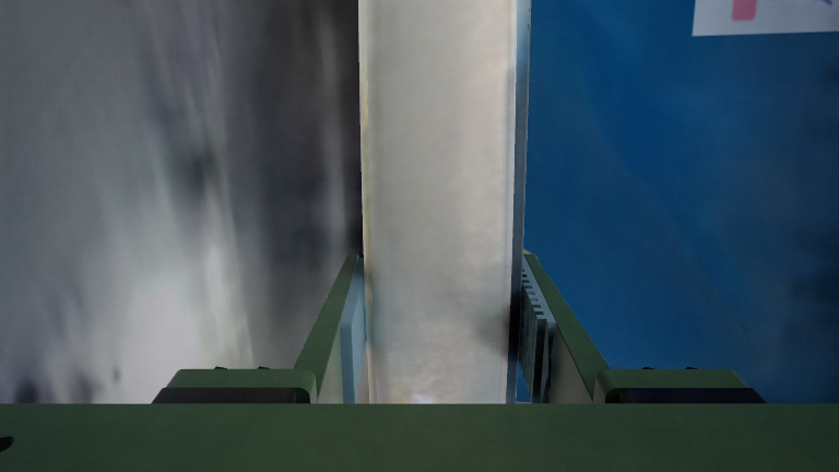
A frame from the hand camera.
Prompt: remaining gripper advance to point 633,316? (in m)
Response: about 0.132 metres

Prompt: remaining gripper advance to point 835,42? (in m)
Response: about 0.132 metres

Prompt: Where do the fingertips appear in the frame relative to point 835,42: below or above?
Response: below

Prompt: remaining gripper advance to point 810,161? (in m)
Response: about 0.129 metres

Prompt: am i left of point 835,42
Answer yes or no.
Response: yes

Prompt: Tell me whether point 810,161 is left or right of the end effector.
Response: right

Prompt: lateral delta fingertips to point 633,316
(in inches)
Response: 4.5 inches right

